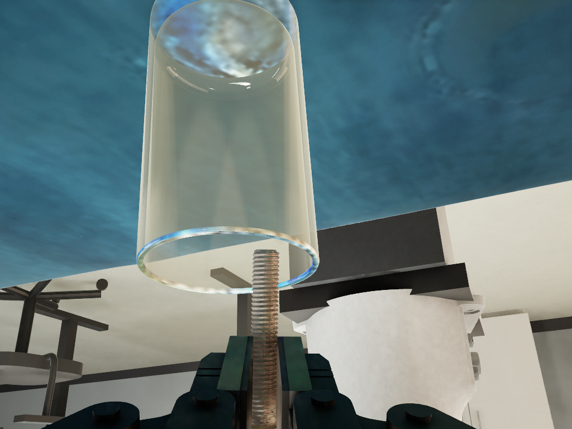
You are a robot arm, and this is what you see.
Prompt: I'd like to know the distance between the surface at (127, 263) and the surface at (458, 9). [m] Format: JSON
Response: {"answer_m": 0.319}

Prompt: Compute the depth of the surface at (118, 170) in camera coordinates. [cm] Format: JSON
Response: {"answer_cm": 29.5}

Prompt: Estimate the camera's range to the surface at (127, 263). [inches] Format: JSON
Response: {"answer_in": 16.8}

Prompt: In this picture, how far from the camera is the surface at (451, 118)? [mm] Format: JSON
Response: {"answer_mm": 260}

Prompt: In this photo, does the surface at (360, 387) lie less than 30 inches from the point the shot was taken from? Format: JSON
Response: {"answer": true}

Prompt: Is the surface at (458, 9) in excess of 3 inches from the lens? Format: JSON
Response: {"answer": true}

